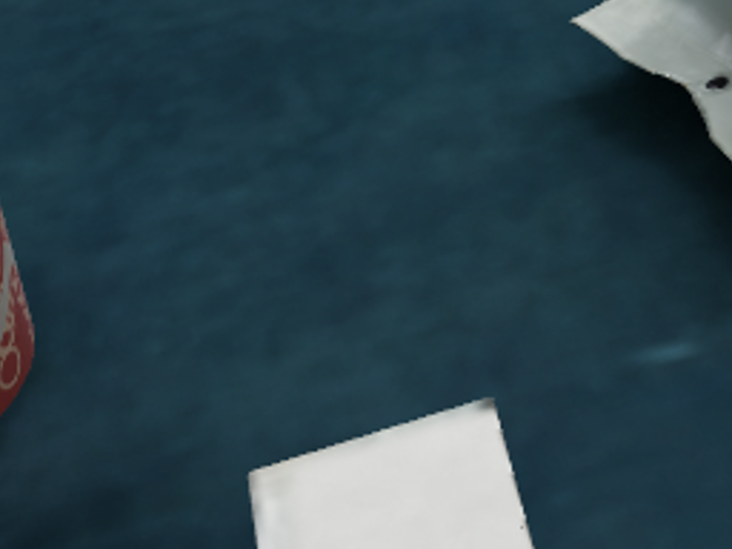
sensor-to-pixel (650, 476) distance	42.0 centimeters
camera-to-pixel (221, 378) distance	47.8 centimeters
distance from camera to pixel (381, 178)	52.8 centimeters
pixel (121, 132)/pixel (187, 321) closer to camera	Pixel (187, 321)
pixel (84, 324) depth estimate	50.7 centimeters
sensor-to-pixel (659, 152) distance	50.9 centimeters
